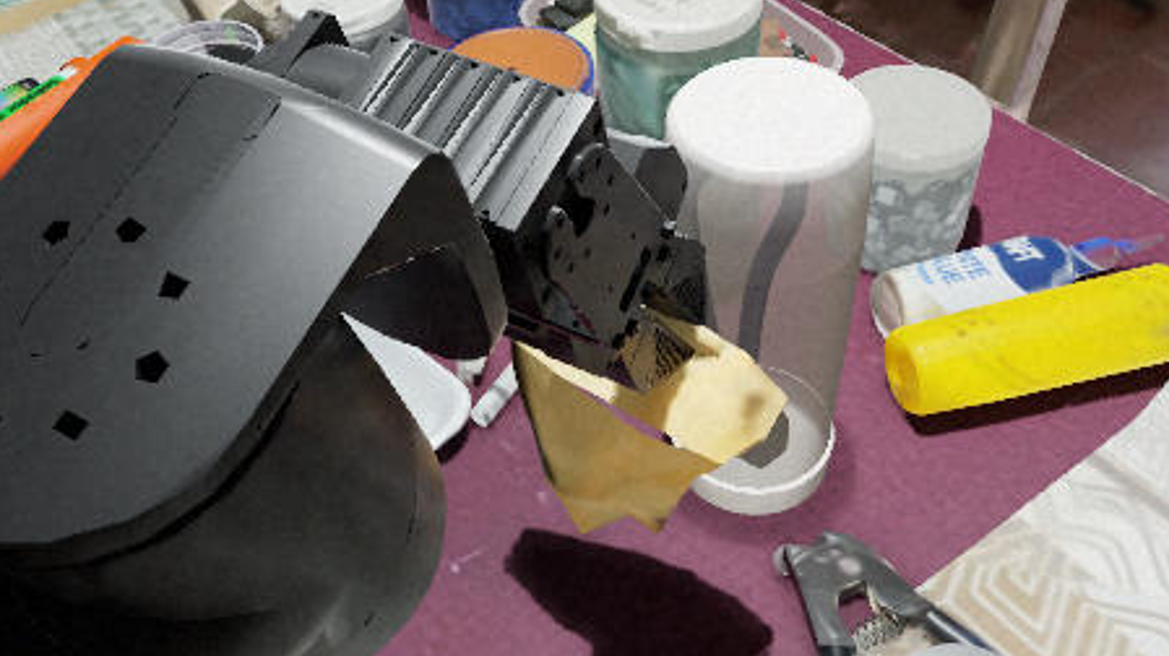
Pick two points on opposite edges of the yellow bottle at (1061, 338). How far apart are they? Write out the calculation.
Real span ≈ 5.9 cm
Endpoints: (1050, 289), (1072, 382)
Span in pixels = √((1072 - 1050)² + (382 - 289)²) = 96 px
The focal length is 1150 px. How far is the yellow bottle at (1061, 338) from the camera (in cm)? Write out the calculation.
Distance = focal length · real span / span in pixels = 1150 · 5.9 / 96 = 70.7 cm
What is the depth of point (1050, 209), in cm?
86.5
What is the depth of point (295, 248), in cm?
19.8
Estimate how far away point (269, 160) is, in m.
0.21
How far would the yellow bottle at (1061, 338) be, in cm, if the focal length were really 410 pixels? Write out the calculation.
Distance = focal length · real span / span in pixels = 410 · 5.9 / 96 = 25.2 cm
